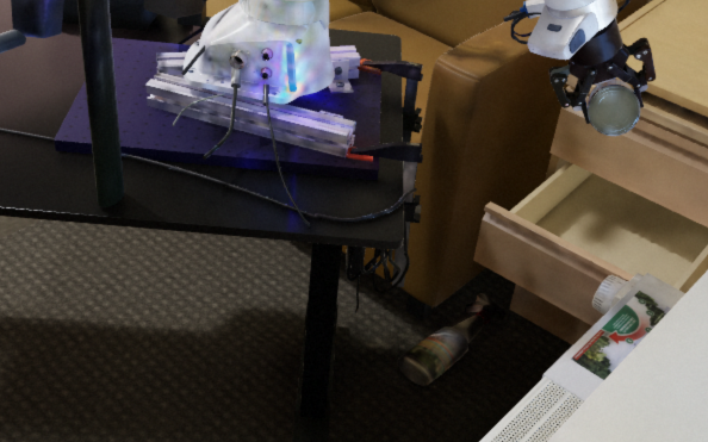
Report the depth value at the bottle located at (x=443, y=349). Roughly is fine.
About 7 feet
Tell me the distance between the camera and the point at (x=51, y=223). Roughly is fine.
About 8 feet
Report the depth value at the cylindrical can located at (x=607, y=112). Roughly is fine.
About 4 feet
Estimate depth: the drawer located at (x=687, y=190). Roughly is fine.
About 6 feet
